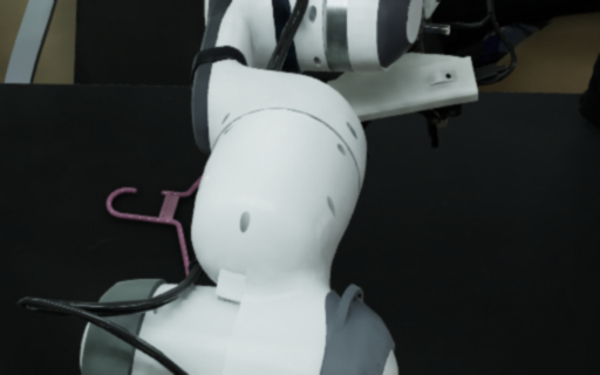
> If you stretched a string from the pink hanger located at column 165, row 216 straight to the point at column 26, row 115, how long would it be? Answer in feet. Tell me briefly.
Just about 0.9 feet.
> Is it more than 20 feet from the camera to the point at column 131, row 75? (Y/N)
N
> camera to the pink hanger located at column 165, row 216 distance pls
Answer in feet. Tell me briefly.
Close to 7.0 feet.
> From this vantage point, how far off is the point at column 205, row 320? Answer in feet. Tell me briefly.
Roughly 3.5 feet from the viewpoint.
> How do the point at column 26, row 115 and the point at column 590, row 47 compare, which is closer to the camera? Answer in a sentence.
The point at column 26, row 115 is closer to the camera.
> What's the camera depth reading for the point at column 363, row 59? Answer in feet. Tell me briefly.
Close to 4.4 feet.
> Along the camera's viewing axis, how much farther is the point at column 403, row 335 than the point at column 277, row 181? Answer in feet. Tell me briefly.
The point at column 403, row 335 is 3.1 feet farther back.
> Measure the point at column 403, row 335 to the point at column 131, row 75, straight line. Answer in feet. Tell me briefly.
Straight line: 2.6 feet.
